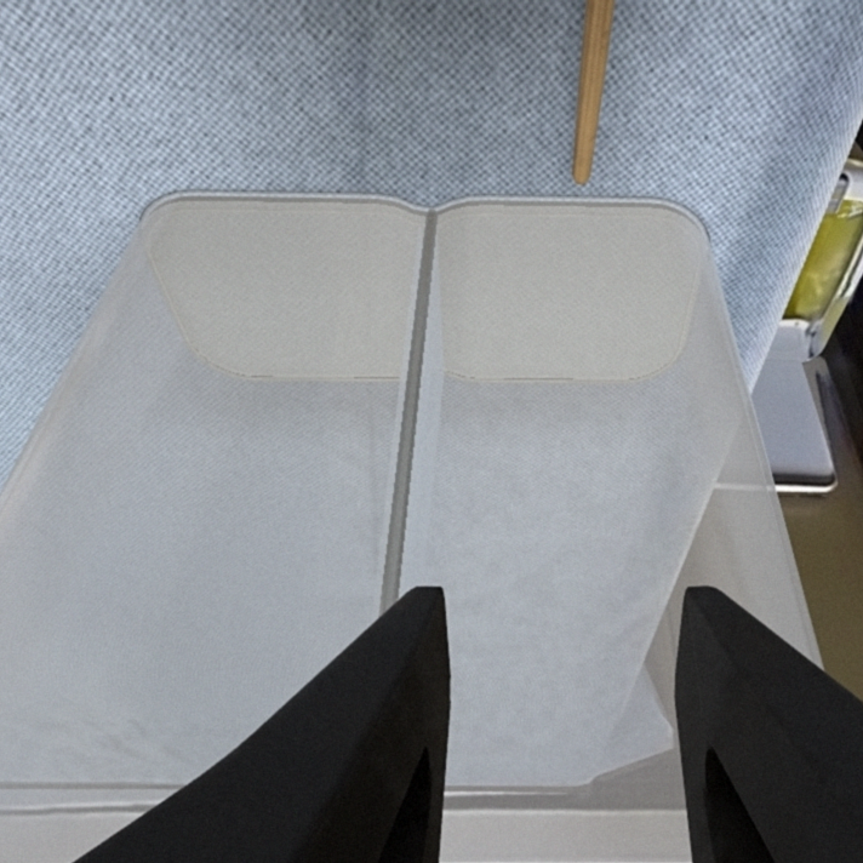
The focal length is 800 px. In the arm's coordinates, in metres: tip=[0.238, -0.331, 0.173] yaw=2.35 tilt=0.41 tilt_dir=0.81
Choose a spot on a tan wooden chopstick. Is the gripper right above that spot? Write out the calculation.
Tan wooden chopstick: pixel (599, 28)
Spot straight below the gripper: (541, 9)
Gap right in the picture: about 0.011 m
Gap up in the picture: about -0.001 m
Picture right, in the arm's axes = (cos(yaw), sin(yaw)) = (cos(2.35), sin(2.35)) = (-0.703, 0.711)
Picture up, in the arm's axes = (-sin(yaw), cos(yaw)) = (-0.711, -0.703)
Move = gap right * picture right + gap up * picture up = 0.011 * (-0.703, 0.711) + (-0.001) * (-0.711, -0.703) = (-0.007, 0.009) m
Target = tip + move = (0.238, -0.331) + (-0.007, 0.009) = (0.231, -0.322) m
Distance to move = sqrt((-0.007)^2 + 0.009^2) = 0.011 m
Lined up (within 0.02 m)? 0.011 < 0.02, so yes
